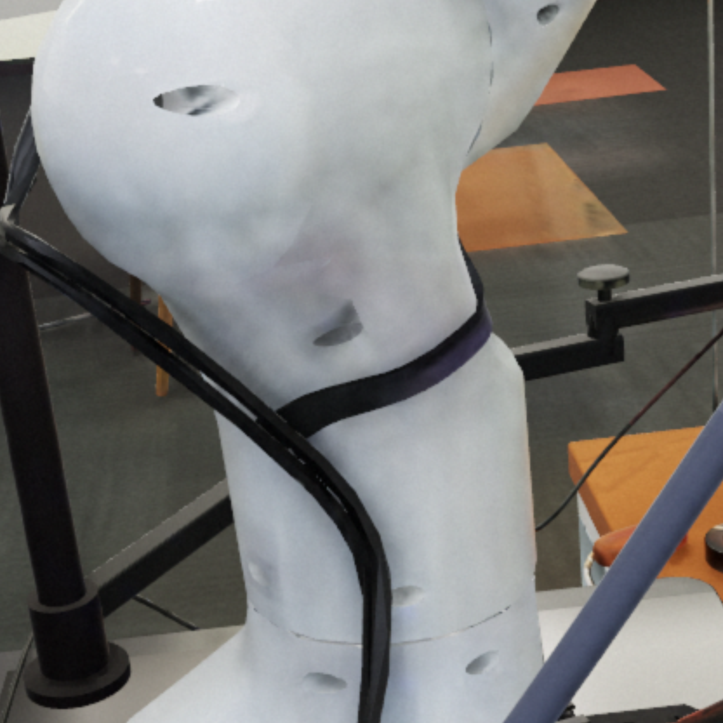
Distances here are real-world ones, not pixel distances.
Distance (pixel (150, 2), pixel (277, 218)) - 65 mm
pixel (565, 16) camera depth - 506 mm
pixel (106, 139) depth - 405 mm
